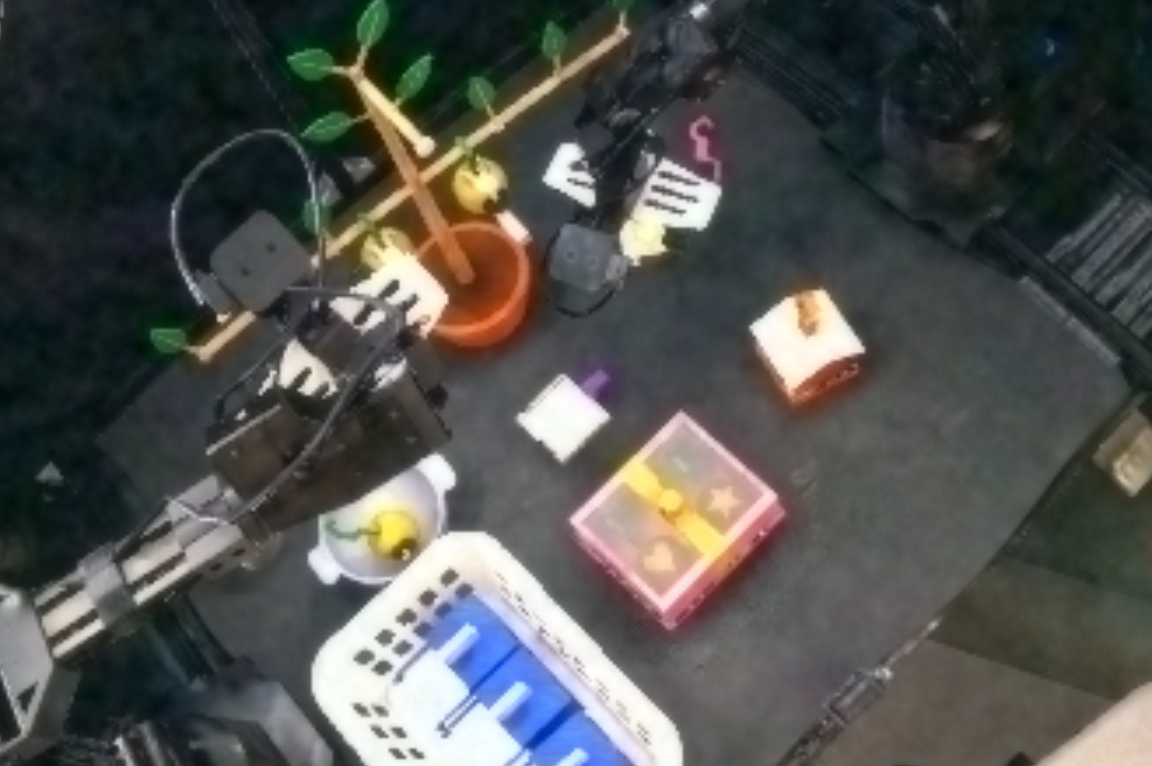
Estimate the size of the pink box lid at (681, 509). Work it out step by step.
Real size ≈ 13.8 cm
Endpoints: (618, 573), (733, 458)
Apparent size = √((733 - 618)² + (573 - 458)²) = 163 px
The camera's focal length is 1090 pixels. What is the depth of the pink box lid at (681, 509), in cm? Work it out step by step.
Depth = focal length · real size / apparent size = 1090 · 13.8 / 163 = 92.3 cm
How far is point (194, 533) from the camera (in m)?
0.535
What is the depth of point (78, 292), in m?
0.972
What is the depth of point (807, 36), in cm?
115.0
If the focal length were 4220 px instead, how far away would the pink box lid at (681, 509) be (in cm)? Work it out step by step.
Depth = focal length · real size / apparent size = 4220 · 13.8 / 163 = 357.3 cm
